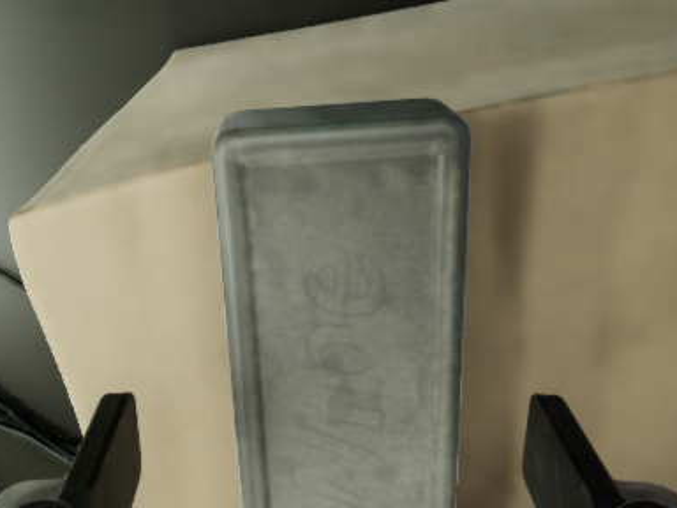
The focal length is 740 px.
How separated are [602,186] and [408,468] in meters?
0.082

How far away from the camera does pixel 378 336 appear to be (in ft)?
0.533

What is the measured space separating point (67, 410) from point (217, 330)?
14.45 inches

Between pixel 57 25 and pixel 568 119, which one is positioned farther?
pixel 57 25

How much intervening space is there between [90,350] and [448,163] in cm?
10.6

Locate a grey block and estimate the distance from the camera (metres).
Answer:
(342, 186), 0.150 metres

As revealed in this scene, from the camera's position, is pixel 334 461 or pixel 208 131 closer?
pixel 334 461

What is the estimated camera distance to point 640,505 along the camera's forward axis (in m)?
0.123

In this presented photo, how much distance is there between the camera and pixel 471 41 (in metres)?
0.275

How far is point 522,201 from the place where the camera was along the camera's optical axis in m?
0.182

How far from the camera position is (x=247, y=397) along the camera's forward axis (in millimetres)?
166

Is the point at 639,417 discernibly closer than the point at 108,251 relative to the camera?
No

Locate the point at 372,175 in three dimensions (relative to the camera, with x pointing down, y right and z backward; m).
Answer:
(-0.016, 0.007, -0.150)

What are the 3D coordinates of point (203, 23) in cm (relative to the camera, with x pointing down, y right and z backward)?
(-13.1, -7.7, -41.7)

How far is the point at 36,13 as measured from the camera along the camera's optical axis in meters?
0.410

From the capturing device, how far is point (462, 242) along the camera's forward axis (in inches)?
6.12

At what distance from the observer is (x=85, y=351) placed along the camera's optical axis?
192mm

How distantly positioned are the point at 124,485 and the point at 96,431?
0.047ft
